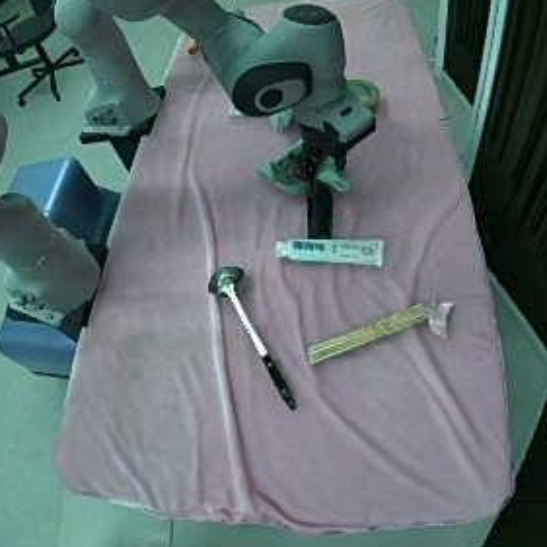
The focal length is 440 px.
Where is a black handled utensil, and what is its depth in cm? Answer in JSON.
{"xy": [224, 283], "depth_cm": 70.0}
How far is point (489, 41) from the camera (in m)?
0.90
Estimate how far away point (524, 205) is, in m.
1.07
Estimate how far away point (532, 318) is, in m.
1.22
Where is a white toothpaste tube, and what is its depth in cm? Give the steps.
Pixel: (366, 250)
Edge pixels: (288, 247), (383, 254)
Apparent size = √((383 - 288)² + (254 - 247)²) = 95 px
Physical size ≈ 16.3 cm
Depth = focal length × physical size / apparent size = 440 × 16.3 / 95 = 75.5 cm
